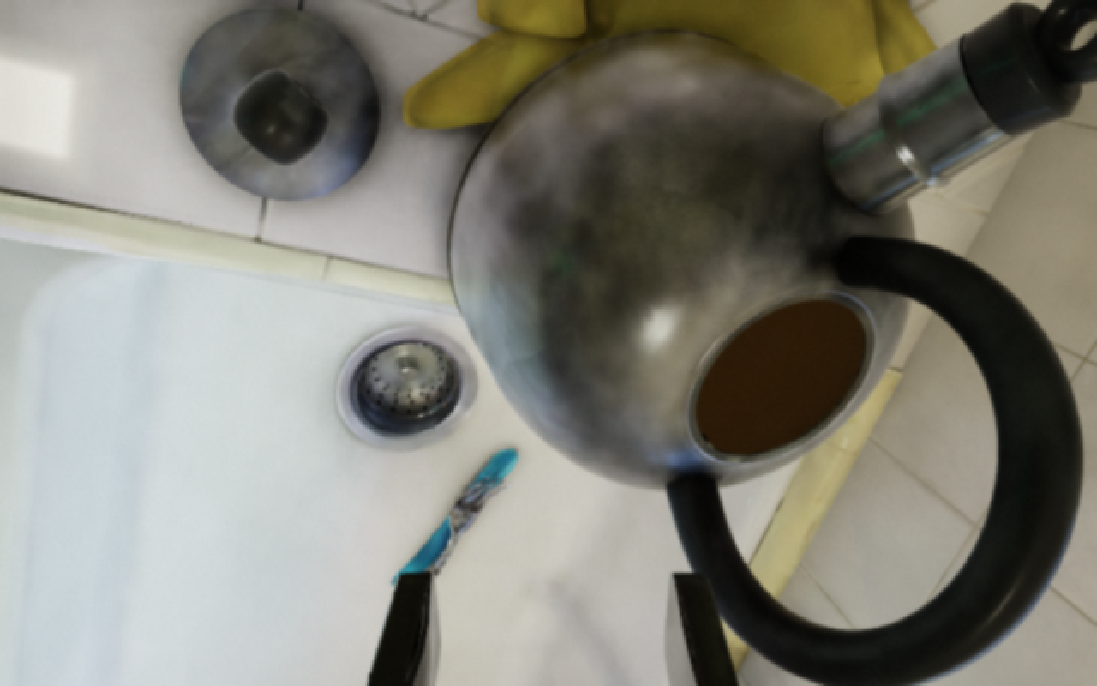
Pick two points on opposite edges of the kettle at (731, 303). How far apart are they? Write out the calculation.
Real span ≈ 24.0 cm
Opposite edges: (561, 60), (980, 659)
Apparent span = √((980 − 561)² + (659 − 60)²) = 731 px
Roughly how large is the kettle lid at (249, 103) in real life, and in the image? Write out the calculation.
Real span ≈ 7.3 cm
Opposite edges: (180, 103), (378, 103)
Apparent span = 378 − 180 = 198 px
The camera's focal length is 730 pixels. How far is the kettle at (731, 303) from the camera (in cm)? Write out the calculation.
Distance from the camera = focal length × real span ÷ apparent span = 730 × 24.0 ÷ 731 = 24.0 cm
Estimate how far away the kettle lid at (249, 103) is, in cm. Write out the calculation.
Distance from the camera = focal length × real span ÷ apparent span = 730 × 7.3 ÷ 198 = 26.9 cm
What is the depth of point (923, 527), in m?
0.449
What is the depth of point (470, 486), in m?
0.635
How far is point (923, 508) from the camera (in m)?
0.451
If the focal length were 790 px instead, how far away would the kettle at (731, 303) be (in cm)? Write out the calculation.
Distance from the camera = focal length × real span ÷ apparent span = 790 × 24.0 ÷ 731 = 25.9 cm
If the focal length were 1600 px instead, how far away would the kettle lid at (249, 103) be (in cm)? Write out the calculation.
Distance from the camera = focal length × real span ÷ apparent span = 1600 × 7.3 ÷ 198 = 59.0 cm
